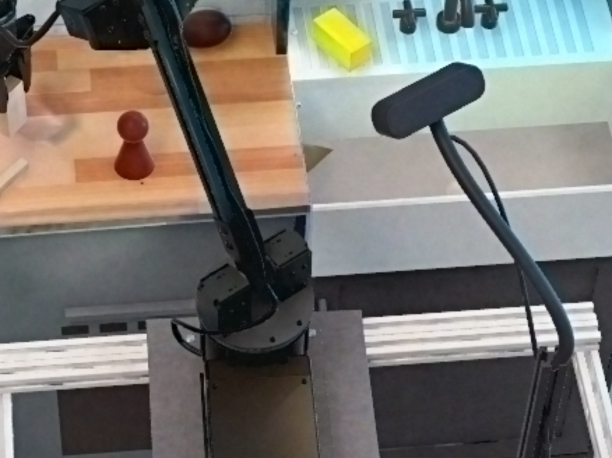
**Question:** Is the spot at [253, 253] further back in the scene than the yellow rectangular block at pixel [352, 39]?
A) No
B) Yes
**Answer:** A

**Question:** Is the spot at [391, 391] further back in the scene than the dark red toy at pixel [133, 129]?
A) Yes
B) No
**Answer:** A

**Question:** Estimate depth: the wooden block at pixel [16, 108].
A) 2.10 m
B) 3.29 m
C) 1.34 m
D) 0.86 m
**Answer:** A

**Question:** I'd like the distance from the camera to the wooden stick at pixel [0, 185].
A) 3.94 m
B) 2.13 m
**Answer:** B

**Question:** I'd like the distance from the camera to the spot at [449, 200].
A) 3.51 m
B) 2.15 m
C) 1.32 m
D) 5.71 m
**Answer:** B

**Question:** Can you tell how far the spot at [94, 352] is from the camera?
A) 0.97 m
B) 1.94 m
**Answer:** B

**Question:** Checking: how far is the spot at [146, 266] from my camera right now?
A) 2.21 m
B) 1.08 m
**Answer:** A

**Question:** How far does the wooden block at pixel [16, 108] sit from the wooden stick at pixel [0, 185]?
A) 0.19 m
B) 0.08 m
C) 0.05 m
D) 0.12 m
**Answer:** B

